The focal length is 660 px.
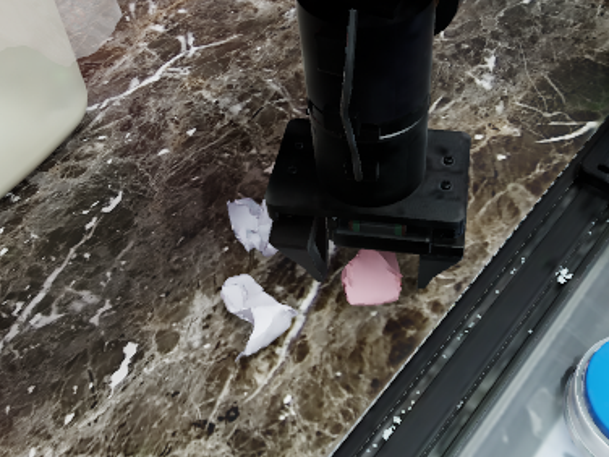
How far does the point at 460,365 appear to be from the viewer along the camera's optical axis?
15.16 inches

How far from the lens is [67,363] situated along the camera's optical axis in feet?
1.374

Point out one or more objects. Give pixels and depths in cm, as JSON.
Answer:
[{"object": "pink paper scrap", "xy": [361, 273], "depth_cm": 41.7}, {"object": "white crumpled scrap", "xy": [276, 321], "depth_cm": 39.5}]

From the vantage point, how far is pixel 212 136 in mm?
530

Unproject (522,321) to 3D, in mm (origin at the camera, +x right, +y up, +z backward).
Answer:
(139, -60, -406)

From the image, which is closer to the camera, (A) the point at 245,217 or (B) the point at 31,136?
(A) the point at 245,217

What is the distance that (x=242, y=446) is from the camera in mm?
372

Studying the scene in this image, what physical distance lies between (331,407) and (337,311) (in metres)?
0.065

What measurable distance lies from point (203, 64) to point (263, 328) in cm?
28.8

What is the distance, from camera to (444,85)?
0.541 meters

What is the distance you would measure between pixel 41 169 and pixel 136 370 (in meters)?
0.200

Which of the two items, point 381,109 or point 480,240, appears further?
point 480,240

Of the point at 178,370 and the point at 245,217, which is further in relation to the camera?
the point at 245,217

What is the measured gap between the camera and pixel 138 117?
0.553 metres

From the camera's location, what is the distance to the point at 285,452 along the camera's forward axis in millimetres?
367

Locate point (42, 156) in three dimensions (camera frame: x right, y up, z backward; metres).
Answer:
(-0.191, 0.052, -0.513)

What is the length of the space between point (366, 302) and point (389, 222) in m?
0.098

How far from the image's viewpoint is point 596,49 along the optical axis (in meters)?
0.550
